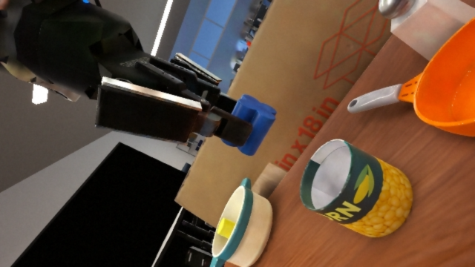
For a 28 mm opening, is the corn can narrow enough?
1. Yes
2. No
2.

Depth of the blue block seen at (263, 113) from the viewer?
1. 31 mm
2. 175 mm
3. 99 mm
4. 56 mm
2.

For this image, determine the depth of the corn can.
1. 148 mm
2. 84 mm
1.

